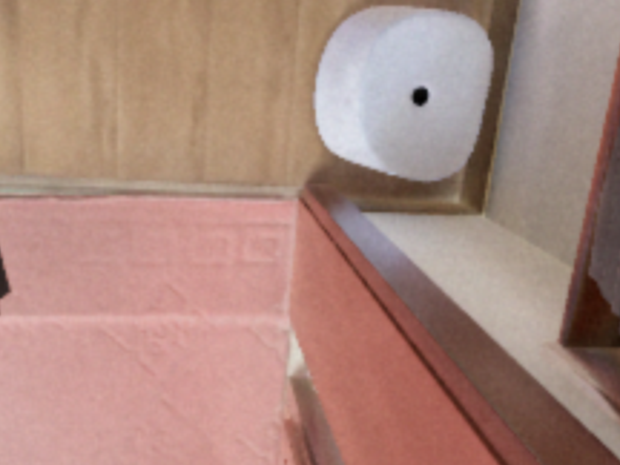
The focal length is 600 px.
**Question:** How much distance separates the camera from the small white round stool at column 374, row 104, in inches?
**Answer:** The camera is 35.5 inches from the small white round stool at column 374, row 104.

**Question:** Find the depth of point column 282, row 199. In inches, please.
**Answer:** The depth is 45.0 inches.

**Question:** Compute the depth of point column 486, row 417 in camera coordinates. In inches, please.
**Answer:** Maybe 18.0 inches.

**Question:** Point column 463, row 446 further away than point column 400, row 457? (yes/no)
**Answer:** no

